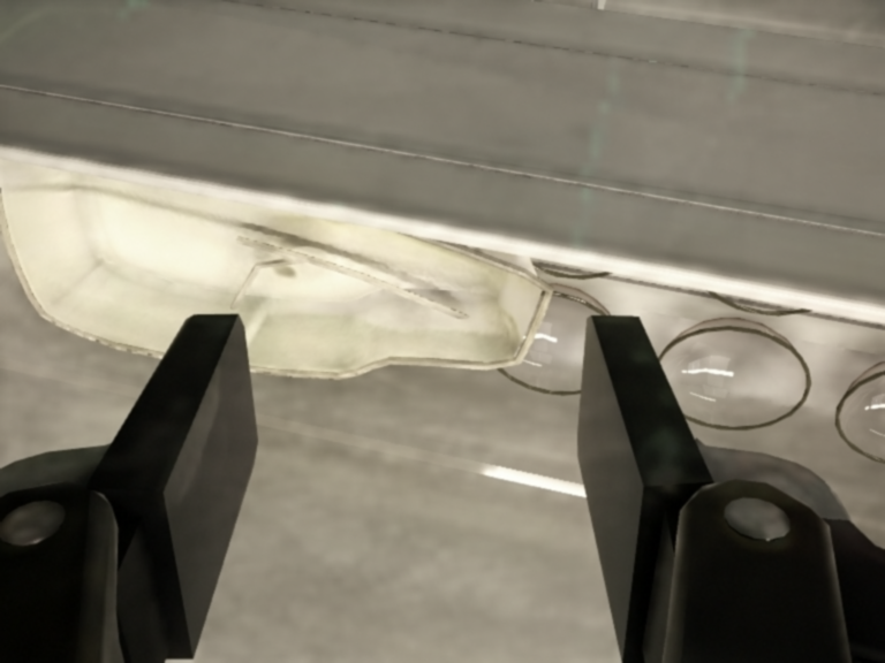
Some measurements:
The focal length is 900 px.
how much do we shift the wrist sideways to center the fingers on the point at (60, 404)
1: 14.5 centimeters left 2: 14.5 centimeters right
1

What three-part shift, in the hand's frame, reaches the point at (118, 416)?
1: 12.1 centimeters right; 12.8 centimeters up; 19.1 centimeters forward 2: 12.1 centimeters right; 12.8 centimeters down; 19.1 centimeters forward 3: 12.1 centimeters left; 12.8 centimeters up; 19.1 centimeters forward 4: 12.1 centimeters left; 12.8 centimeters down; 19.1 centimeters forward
4

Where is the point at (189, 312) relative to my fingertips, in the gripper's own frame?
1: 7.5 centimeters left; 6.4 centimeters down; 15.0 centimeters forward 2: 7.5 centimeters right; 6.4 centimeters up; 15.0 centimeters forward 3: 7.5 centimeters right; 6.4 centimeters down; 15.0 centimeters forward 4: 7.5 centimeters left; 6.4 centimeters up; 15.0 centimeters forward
1

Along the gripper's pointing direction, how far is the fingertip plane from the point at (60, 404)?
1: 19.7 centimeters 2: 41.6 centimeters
1

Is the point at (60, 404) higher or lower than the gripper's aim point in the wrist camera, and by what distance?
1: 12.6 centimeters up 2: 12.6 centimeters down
2

